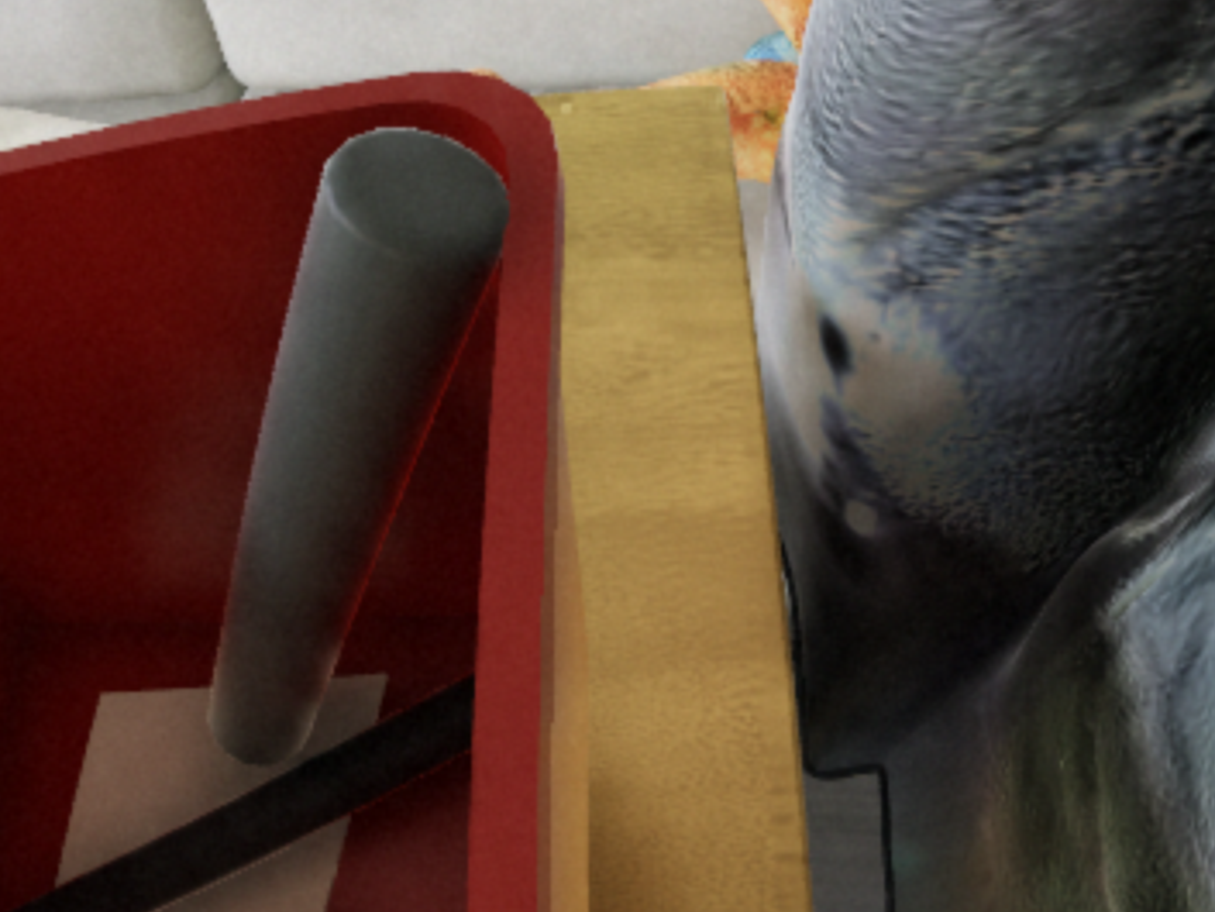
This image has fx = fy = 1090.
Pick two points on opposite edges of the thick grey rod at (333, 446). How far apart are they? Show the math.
Physical size ≈ 1.5 cm
Endpoints: (262, 429), (412, 466)
Apparent size = √((412 − 262)² + (466 − 429)²) = 154 px
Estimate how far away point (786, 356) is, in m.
0.342
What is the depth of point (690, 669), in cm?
20.7
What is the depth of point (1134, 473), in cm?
28.6
